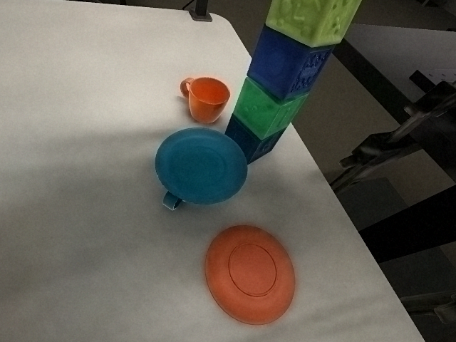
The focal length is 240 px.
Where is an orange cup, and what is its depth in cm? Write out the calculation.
Location: (209, 92)
Edges: (199, 77), (217, 118)
Span in pixels = √((217 - 199)² + (118 - 77)²) = 45 px
Real span ≈ 6.4 cm
Depth = focal length · real span / span in pixels = 240 · 6.4 / 45 = 34.1 cm
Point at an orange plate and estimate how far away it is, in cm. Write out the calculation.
Location: (249, 276)
Edges: (219, 305), (280, 244)
Span in pixels = √((280 - 219)² + (305 - 244)²) = 86 px
Real span ≈ 9.2 cm
Depth = focal length · real span / span in pixels = 240 · 9.2 / 86 = 25.7 cm
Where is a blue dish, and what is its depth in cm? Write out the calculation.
Location: (197, 158)
Edges: (155, 166), (247, 166)
Span in pixels = 247 - 155 = 92 px
Real span ≈ 9.7 cm
Depth = focal length · real span / span in pixels = 240 · 9.7 / 92 = 25.3 cm
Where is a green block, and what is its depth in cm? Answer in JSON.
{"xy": [266, 110], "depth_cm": 26.2}
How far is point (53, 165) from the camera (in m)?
0.27
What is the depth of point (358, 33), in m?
0.36
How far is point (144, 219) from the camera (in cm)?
25.8
